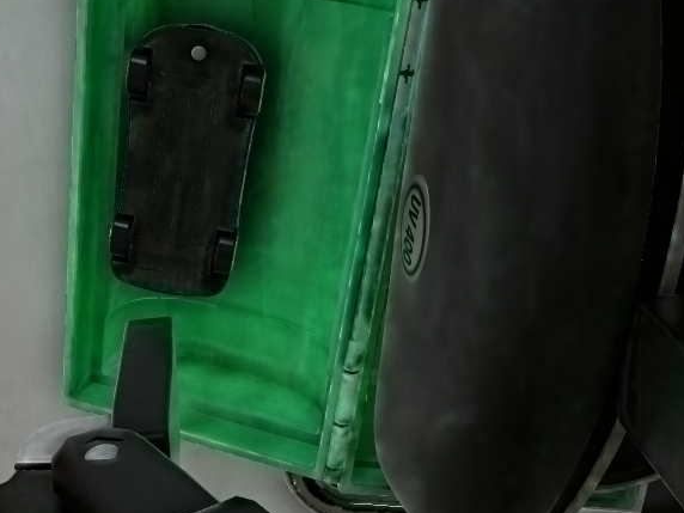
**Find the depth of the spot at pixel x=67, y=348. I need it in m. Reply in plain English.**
Looking through the camera, the spot at pixel x=67, y=348 is about 0.268 meters away.

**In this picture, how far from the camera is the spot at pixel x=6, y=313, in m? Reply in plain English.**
Relative to the camera, the spot at pixel x=6, y=313 sits at a depth of 0.293 meters.

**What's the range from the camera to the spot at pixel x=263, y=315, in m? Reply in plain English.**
The camera is separated from the spot at pixel x=263, y=315 by 0.286 meters.

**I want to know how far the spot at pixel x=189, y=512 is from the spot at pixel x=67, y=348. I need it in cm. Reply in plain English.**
The distance from the spot at pixel x=189, y=512 to the spot at pixel x=67, y=348 is 17.8 centimeters.

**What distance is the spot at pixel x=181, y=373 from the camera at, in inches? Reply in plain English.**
From the viewpoint of this photo, the spot at pixel x=181, y=373 is 11.4 inches away.

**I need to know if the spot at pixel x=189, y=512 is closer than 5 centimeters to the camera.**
no

